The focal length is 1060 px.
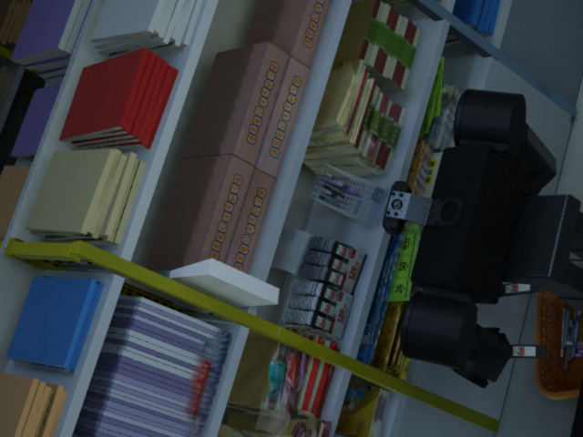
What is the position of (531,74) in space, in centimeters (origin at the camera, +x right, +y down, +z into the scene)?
(66.9, -40.3, 295.7)

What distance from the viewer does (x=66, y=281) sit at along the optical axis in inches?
85.81

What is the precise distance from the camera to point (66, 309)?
2133 mm

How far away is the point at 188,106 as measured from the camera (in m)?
2.613

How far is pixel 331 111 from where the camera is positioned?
2602mm

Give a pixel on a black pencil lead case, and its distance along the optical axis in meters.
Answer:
[528, 353], 2.598 meters

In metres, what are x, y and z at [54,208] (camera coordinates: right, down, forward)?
(-0.496, -0.022, 2.218)

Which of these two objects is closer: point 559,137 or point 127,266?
point 127,266

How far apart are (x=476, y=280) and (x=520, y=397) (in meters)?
1.114

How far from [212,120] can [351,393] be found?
2.575ft

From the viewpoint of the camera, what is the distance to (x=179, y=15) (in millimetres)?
2241

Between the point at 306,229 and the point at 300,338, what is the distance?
46.7 centimetres

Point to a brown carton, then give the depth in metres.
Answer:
(202, 235), 2.307 metres

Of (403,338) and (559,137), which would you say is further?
(559,137)

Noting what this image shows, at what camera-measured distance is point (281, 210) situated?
2.382 meters

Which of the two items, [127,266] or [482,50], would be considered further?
[482,50]

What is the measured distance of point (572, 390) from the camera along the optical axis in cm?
263.2

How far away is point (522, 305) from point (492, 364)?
0.857 m

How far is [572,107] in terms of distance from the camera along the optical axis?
306.5 cm
